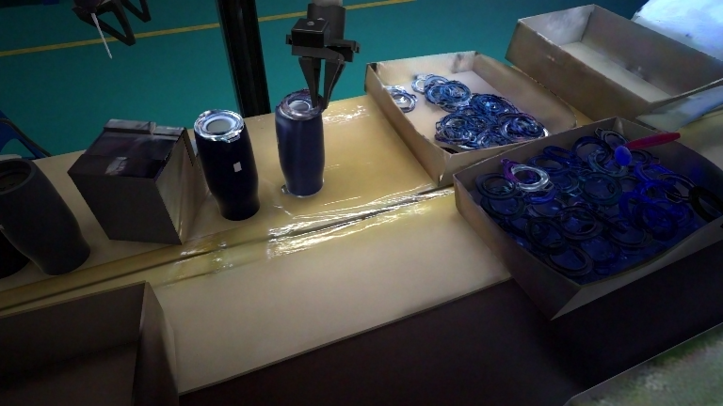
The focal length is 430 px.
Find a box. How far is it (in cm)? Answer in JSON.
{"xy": [166, 197], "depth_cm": 62.3}
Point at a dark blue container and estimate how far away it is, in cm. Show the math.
Location: (225, 172)
Opposite edges: (205, 177), (255, 166)
Span in pixels = √((255 - 205)² + (177 - 166)²) = 51 px
Actual span ≈ 7.9 cm
Distance from the camera = focal length × actual span / span in pixels = 430 × 7.9 / 51 = 66.6 cm
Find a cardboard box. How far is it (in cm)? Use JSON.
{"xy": [560, 300], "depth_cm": 59.2}
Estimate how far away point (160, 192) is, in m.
0.60
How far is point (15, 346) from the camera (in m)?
0.52
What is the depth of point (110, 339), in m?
0.56
